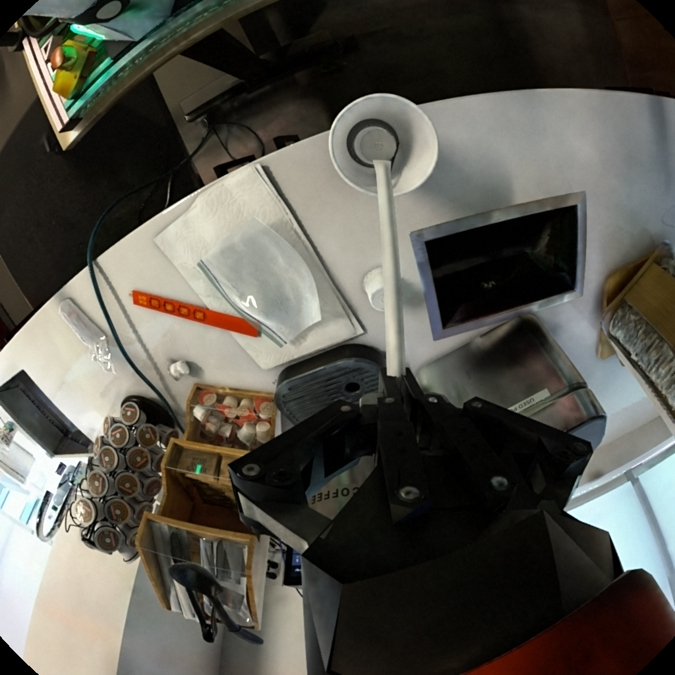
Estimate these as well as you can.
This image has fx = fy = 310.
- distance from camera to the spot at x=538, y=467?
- 8.8 centimeters.
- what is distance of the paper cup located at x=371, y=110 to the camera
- 23.6 centimeters.
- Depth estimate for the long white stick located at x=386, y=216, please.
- 17.6 centimeters.
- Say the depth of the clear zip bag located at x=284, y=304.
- 41.7 centimeters.
